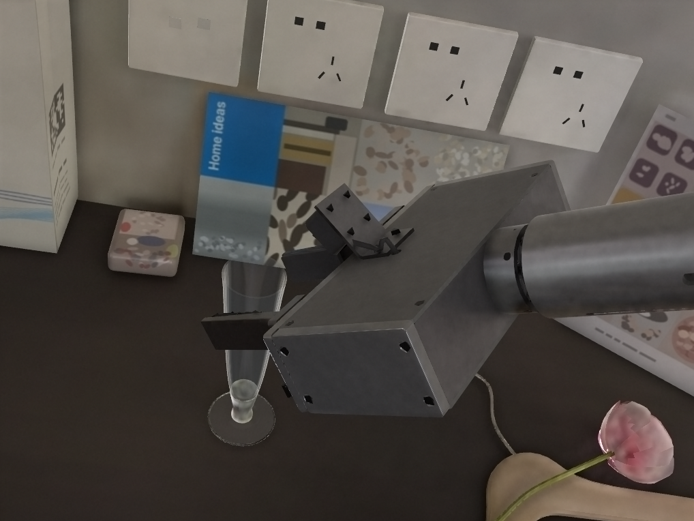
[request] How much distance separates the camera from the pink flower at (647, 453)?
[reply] About 21.2 inches
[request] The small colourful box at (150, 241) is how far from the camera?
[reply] About 24.9 inches
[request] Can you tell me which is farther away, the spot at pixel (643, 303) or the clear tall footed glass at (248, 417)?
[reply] The clear tall footed glass at (248, 417)
